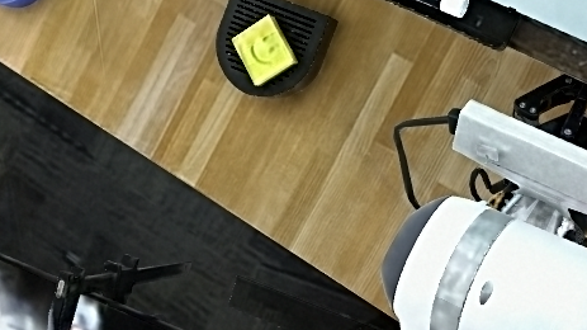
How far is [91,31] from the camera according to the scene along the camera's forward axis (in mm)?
1057

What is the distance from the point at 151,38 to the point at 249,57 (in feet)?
0.53

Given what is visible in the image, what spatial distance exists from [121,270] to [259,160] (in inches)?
8.06

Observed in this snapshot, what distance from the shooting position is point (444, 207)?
53.4 centimetres

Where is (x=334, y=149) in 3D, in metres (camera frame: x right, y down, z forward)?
(0.045, -0.017, 0.920)

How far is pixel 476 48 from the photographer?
858 millimetres

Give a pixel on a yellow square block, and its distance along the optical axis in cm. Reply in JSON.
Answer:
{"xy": [255, 42], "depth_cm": 91.6}

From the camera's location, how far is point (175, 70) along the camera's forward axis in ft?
3.30

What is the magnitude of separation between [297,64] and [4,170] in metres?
1.33

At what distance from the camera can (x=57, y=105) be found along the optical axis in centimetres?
200.2

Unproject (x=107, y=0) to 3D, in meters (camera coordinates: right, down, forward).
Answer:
(-0.220, -0.197, 1.050)

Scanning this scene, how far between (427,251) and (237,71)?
1.548ft

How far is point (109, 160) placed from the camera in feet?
6.36

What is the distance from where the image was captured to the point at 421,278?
0.52 meters

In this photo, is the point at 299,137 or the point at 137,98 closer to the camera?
the point at 299,137

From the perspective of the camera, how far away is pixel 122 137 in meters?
1.03
